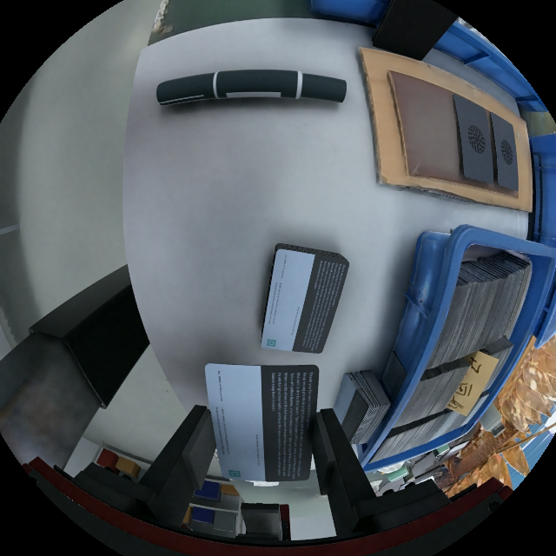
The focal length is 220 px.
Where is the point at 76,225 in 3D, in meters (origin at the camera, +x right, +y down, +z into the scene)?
(-1.182, -0.308, 0.870)

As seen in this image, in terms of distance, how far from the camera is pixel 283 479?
94 millimetres

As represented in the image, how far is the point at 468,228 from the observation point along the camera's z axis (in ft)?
0.348

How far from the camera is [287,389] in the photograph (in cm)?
9.4

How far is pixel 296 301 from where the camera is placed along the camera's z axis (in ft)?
0.537

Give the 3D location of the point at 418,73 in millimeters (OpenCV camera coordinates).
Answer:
(125, -183, 104)

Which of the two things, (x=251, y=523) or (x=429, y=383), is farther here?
(x=429, y=383)

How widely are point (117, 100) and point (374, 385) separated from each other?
146.1 centimetres

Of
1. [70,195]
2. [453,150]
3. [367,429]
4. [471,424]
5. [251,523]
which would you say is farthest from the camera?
[70,195]

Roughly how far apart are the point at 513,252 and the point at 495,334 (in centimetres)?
11.5

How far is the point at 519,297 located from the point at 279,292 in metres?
0.267

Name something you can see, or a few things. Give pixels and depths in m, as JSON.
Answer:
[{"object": "flat brown board", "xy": [433, 148], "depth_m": 0.131}, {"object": "black marker pen", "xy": [175, 92], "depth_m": 0.107}, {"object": "brown cardboard board", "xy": [391, 161], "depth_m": 0.141}]

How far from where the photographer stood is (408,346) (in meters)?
0.177

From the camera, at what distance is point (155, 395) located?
133.3 centimetres

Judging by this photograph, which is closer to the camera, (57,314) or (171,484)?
(171,484)

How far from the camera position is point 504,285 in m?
0.127

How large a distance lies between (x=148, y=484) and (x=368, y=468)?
1.175 feet

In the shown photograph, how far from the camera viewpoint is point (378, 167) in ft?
0.474
